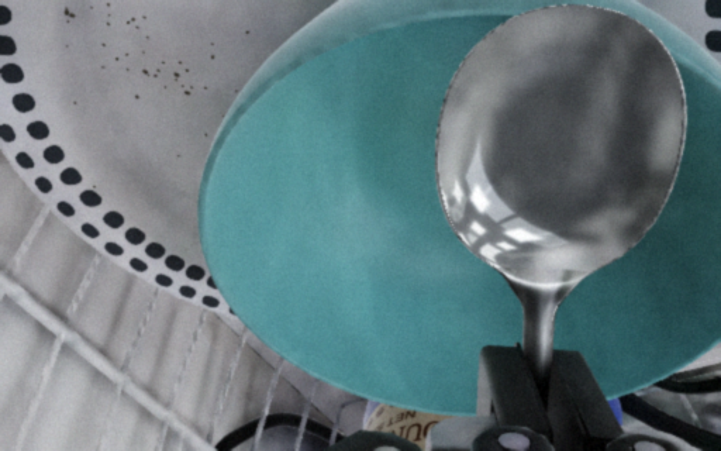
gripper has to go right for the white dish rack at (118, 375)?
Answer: No
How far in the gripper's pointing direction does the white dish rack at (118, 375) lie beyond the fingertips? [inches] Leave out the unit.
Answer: 8.8
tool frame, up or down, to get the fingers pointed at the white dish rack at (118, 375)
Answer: down
